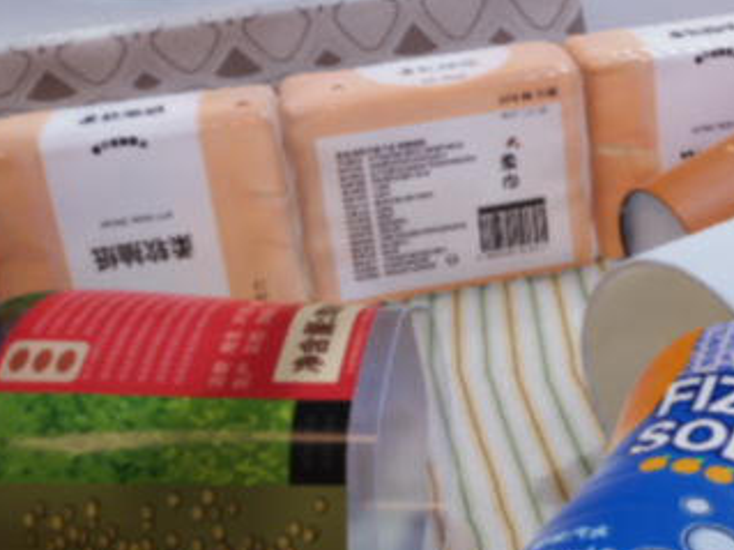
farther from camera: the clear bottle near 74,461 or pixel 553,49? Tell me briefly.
Probably pixel 553,49.
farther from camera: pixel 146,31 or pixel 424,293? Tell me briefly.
Probably pixel 146,31.
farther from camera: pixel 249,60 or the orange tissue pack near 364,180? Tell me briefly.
Probably pixel 249,60.
